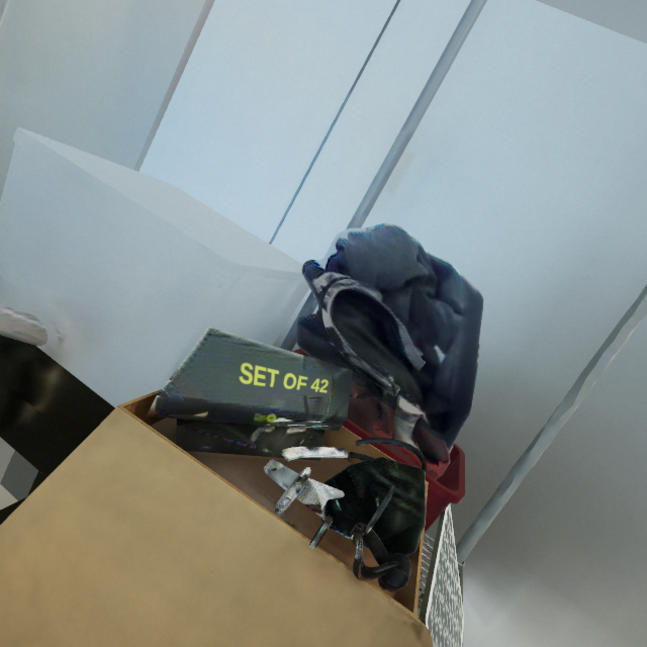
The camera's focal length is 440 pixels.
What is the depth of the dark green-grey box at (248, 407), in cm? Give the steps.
Actual size ≈ 14.1 cm
Edge pixels: (235, 454), (268, 344)
Size in the image = √((268 − 235)² + (454 − 344)²) = 115 px
Distance from the camera = focal length × actual size / size in the image = 440 × 14.1 / 115 = 53.9 cm
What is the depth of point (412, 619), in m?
0.35
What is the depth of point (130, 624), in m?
0.36
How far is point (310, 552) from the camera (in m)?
0.36
